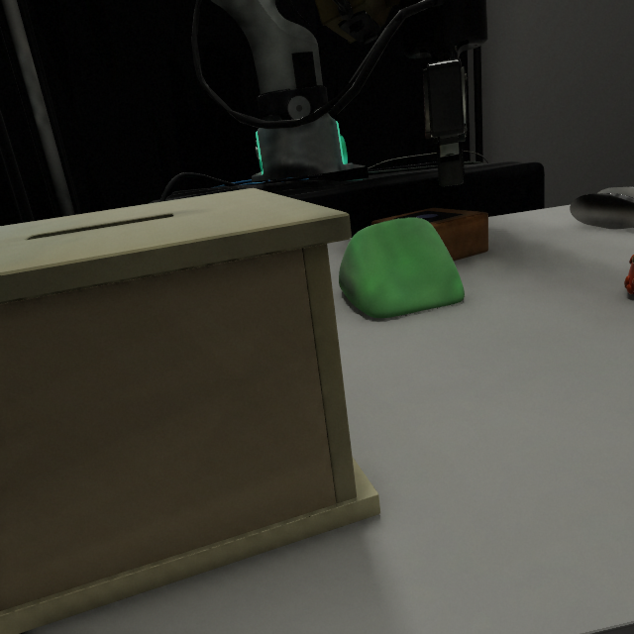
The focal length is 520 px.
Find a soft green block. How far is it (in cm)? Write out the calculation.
Position in the image: (397, 267)
Endpoints: (338, 279), (450, 256)
Size in the image = √((450 − 338)² + (279 − 256)²) = 114 px
Real size ≈ 9.1 cm
Distance from the camera = focal length × real size / size in the image = 520 × 9.1 / 114 = 41.5 cm
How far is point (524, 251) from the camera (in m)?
0.523
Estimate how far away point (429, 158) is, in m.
2.327
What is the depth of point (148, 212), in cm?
23.3
